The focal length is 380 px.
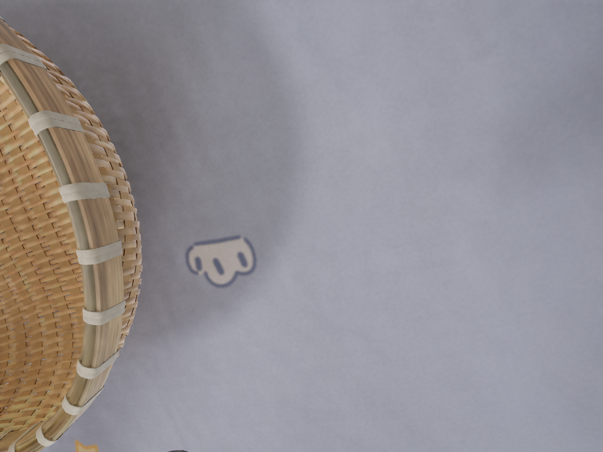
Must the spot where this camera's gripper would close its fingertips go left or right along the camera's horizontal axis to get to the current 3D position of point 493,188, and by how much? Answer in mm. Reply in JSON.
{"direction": "right", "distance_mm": 105}

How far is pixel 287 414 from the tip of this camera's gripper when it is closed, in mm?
199

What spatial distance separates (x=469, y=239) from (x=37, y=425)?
0.26 m

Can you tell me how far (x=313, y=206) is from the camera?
0.777 feet

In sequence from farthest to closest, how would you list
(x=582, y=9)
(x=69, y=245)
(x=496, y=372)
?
(x=69, y=245) → (x=496, y=372) → (x=582, y=9)

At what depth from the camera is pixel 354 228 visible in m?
0.23

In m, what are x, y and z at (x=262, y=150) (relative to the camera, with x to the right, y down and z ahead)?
(-0.025, -0.047, 0.238)

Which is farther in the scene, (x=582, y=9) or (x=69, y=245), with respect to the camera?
(x=69, y=245)

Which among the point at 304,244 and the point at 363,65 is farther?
the point at 304,244

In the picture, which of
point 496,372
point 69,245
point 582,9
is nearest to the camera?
point 582,9

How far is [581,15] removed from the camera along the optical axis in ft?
0.61

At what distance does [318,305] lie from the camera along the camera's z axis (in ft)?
0.82

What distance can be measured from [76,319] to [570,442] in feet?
1.05

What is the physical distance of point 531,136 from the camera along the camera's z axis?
20.0 cm

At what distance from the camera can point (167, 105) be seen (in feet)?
0.81

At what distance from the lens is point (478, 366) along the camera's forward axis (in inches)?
9.08

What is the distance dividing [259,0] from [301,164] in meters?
0.10

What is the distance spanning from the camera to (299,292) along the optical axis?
251 millimetres

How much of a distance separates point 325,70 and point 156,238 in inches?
6.32

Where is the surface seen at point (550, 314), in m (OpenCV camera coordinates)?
(0.141, 0.050, 0.215)

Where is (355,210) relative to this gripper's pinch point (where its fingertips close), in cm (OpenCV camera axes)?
(3.2, -6.7, 14.4)

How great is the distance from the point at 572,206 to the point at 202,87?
22.3 cm

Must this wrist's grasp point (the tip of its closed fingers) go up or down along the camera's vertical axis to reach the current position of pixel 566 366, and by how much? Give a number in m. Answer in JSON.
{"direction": "down", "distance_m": 0.023}

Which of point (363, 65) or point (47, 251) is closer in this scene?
point (363, 65)

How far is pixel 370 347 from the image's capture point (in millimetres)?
246

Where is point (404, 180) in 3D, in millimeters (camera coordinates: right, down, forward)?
(60, -26, 221)

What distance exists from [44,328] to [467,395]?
0.29 m
